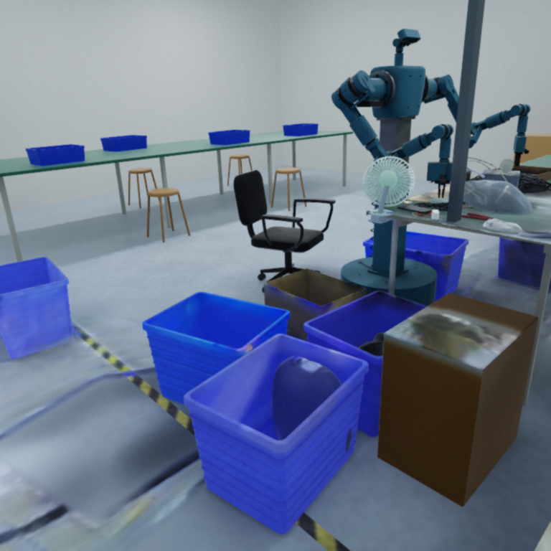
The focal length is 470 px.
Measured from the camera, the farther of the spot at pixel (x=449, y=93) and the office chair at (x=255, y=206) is the office chair at (x=255, y=206).
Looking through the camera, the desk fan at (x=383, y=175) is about 2.00 m away.
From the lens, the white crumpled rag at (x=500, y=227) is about 1.75 m away.
